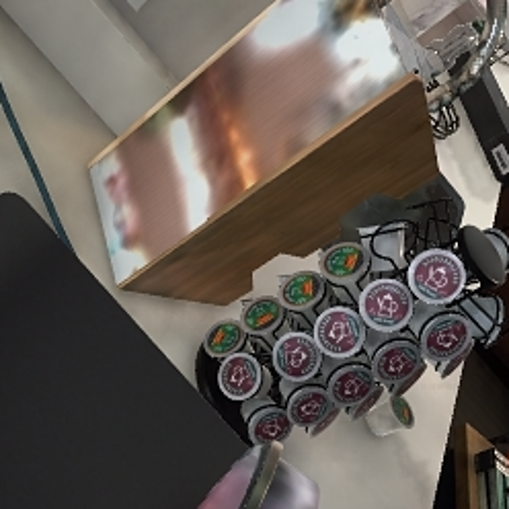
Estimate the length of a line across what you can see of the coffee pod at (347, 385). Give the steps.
Actual size ≈ 4.9 cm
Opposite edges: (328, 385), (375, 385)
Size in pixels = 375 - 328 = 47 px
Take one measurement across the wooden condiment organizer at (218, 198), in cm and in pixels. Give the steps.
Actual size ≈ 24.2 cm
Opposite edges: (207, 60), (321, 246)
Size in pixels = sqrt((321 - 207)^2 + (246 - 60)^2) = 218 px
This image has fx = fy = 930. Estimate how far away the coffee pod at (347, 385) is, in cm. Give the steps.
Distance from the camera = focal length * actual size / size in pixels = 930 * 4.9 / 47 = 97.0 cm
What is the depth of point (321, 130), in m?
0.85
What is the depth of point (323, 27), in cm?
86.1
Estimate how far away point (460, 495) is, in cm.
149.5
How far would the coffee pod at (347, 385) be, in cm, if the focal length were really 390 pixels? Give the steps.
Distance from the camera = focal length * actual size / size in pixels = 390 * 4.9 / 47 = 40.7 cm
